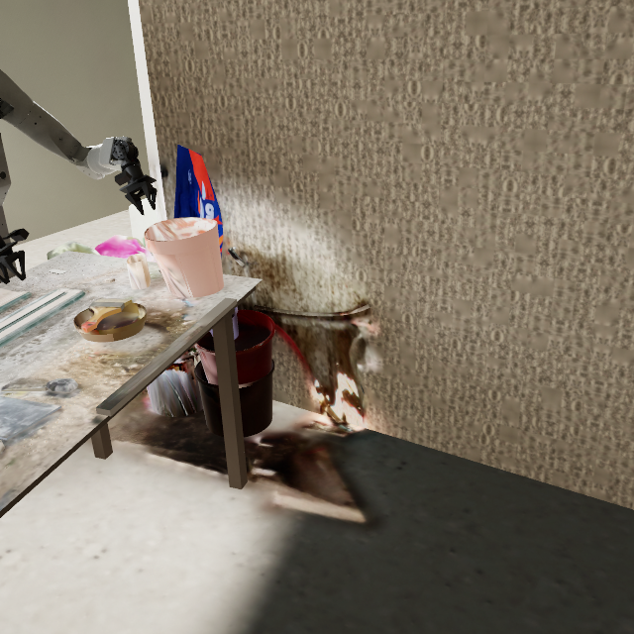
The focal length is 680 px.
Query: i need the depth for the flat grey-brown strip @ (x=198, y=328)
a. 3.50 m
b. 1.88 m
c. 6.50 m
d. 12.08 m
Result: b. 1.88 m
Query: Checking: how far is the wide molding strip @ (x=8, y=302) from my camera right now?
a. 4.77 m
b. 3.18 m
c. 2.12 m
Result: c. 2.12 m
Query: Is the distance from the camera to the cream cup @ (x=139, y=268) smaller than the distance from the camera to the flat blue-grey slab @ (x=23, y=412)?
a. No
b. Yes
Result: a. No
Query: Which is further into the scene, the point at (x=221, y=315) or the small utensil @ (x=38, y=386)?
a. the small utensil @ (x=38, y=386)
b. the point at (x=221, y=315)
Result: b. the point at (x=221, y=315)
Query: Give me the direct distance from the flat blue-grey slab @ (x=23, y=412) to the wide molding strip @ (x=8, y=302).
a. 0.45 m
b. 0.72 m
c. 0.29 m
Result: b. 0.72 m
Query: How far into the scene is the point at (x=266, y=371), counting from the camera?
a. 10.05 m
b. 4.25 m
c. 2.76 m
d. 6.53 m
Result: c. 2.76 m
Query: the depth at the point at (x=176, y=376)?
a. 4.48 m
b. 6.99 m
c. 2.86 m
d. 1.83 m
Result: c. 2.86 m
